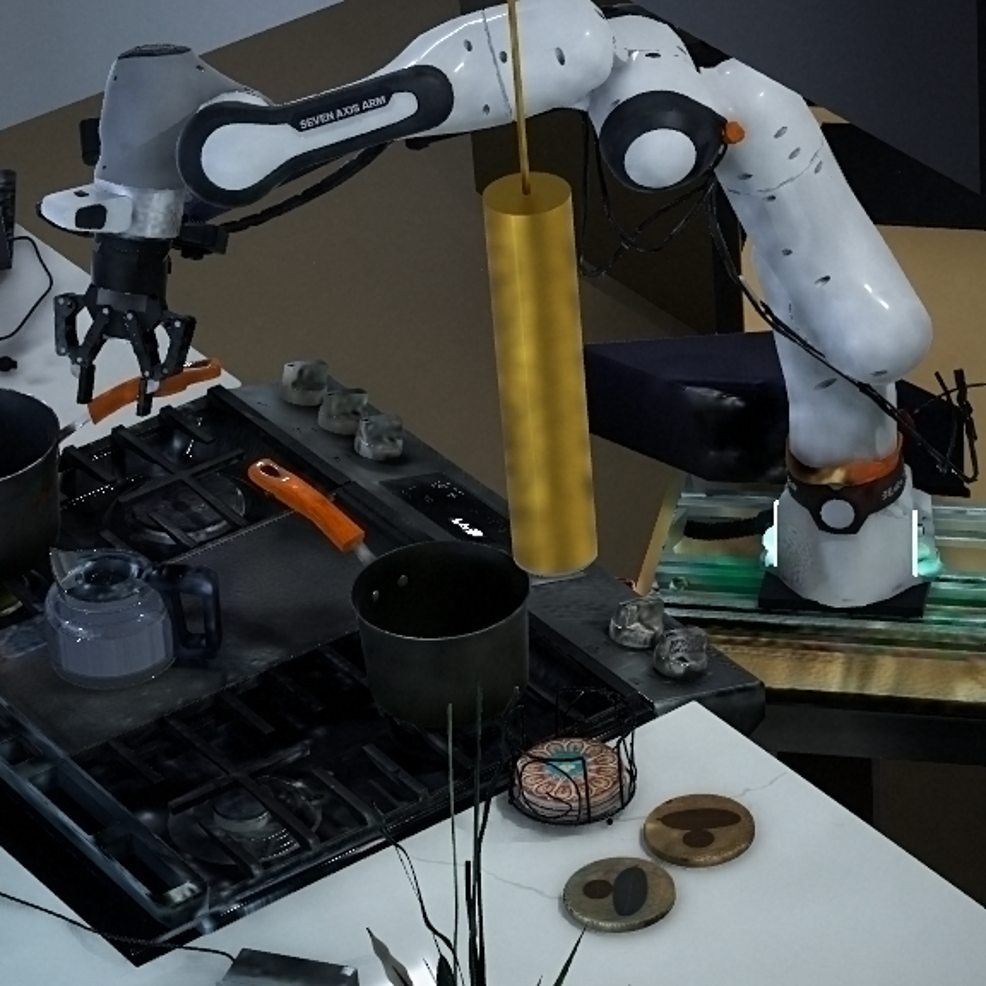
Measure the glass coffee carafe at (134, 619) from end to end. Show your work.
Actual size ≈ 16.8 cm
Edges: (44, 617), (220, 621)
Apparent size = √((220 − 44)² + (621 − 617)²) = 176 px
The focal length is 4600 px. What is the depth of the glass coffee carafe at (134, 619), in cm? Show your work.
Distance from the camera = focal length × actual size / apparent size = 4600 × 16.8 / 176 = 439.1 cm
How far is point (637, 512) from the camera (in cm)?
630.3
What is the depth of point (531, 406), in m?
3.254
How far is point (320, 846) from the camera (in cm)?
416.8
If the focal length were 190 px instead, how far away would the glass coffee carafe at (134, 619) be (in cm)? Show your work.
Distance from the camera = focal length × actual size / apparent size = 190 × 16.8 / 176 = 18.1 cm
